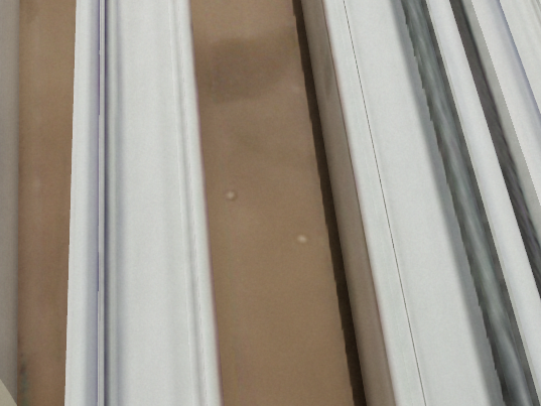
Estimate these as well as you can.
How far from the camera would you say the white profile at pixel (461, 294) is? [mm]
About 216 mm.
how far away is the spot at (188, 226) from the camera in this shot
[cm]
About 22.4 cm.
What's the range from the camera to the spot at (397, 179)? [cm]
About 23.6 cm.
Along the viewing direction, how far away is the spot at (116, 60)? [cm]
About 25.5 cm.
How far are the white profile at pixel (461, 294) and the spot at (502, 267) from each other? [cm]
About 1.7 cm.
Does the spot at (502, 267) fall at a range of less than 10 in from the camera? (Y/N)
Y.
